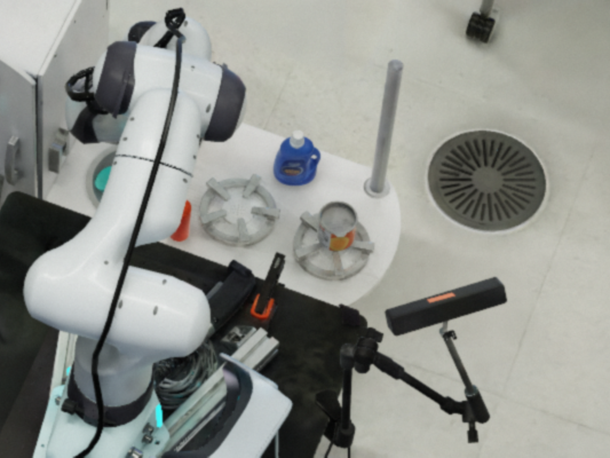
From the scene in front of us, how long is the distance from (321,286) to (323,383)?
1.531ft

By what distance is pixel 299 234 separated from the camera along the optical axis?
4553mm

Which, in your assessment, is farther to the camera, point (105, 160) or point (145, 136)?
point (105, 160)

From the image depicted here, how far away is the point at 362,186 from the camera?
4627 millimetres

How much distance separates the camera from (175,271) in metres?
4.138

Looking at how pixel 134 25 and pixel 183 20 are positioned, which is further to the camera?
pixel 134 25

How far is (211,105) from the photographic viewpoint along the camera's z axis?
12.307ft

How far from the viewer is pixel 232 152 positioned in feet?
15.231

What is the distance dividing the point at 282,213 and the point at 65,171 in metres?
0.376

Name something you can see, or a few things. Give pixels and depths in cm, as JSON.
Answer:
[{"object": "labelled can", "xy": [341, 245], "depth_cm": 451.3}, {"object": "blue bottle", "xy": [290, 172], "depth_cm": 458.1}]

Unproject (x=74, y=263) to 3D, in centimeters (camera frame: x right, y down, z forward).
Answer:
(-30.9, 4.7, 362.4)

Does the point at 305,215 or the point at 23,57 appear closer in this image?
the point at 23,57

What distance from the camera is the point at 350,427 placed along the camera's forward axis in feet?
13.210

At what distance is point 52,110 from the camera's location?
438.0cm

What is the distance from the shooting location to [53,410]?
12.916 ft

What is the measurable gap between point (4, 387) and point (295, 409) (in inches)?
17.19

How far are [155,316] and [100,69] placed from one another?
378 mm

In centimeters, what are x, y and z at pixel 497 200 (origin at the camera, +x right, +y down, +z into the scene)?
(36.8, -5.4, 516.4)
